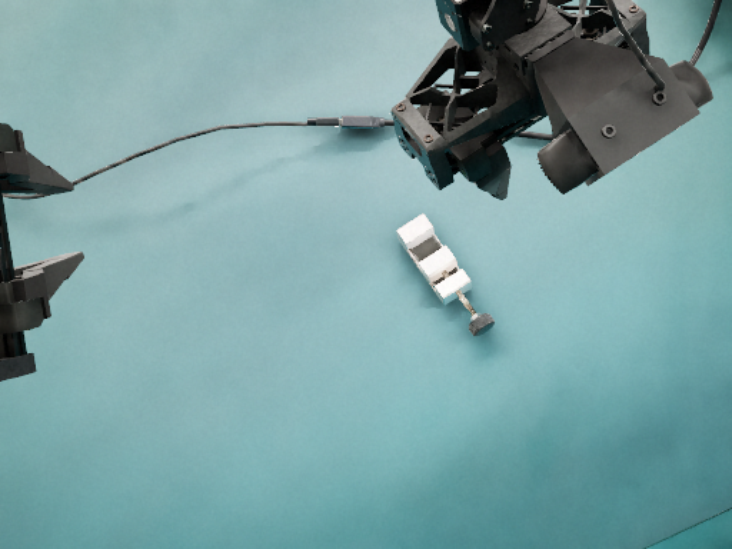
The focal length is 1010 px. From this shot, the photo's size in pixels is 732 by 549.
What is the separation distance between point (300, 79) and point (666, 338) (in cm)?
36.3

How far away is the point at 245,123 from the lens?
0.803 meters

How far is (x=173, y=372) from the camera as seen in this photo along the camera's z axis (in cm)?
77.3

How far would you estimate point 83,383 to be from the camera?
78.0 centimetres

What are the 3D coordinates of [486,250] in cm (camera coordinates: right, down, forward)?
(9.2, -1.8, 77.3)

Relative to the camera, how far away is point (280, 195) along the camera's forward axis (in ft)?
2.667

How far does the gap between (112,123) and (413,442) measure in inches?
14.77

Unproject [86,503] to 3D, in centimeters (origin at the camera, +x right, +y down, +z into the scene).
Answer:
(-20.7, 17.0, 74.7)

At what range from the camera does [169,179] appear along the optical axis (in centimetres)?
83.1

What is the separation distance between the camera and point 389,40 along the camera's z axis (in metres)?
0.849

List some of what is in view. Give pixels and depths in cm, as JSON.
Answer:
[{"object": "black connector", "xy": [363, 120], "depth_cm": 80.5}, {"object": "white block holder", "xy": [452, 288], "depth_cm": 74.7}]

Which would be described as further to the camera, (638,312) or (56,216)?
(56,216)

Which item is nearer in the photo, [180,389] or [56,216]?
[180,389]

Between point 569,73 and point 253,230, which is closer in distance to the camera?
point 569,73

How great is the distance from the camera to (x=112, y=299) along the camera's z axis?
31.54 inches

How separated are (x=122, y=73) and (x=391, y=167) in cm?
25.5

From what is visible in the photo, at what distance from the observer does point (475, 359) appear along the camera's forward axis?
0.745 m

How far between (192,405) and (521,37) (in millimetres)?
387
